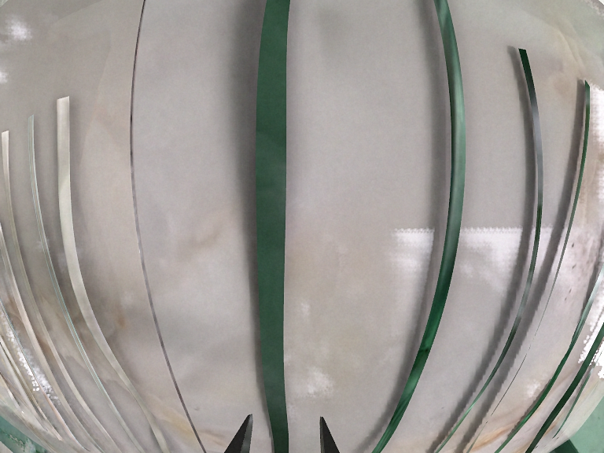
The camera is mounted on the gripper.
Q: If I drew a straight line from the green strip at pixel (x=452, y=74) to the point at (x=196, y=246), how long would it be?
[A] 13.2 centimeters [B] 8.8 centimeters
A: [A] 13.2 centimeters
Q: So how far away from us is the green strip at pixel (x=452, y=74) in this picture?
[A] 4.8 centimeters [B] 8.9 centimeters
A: [B] 8.9 centimeters
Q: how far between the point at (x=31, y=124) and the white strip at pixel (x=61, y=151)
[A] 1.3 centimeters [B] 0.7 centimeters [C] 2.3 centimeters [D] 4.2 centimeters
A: [D] 4.2 centimeters
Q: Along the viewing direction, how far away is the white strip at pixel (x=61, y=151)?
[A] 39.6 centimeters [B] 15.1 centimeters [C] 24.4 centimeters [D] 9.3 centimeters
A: [D] 9.3 centimeters
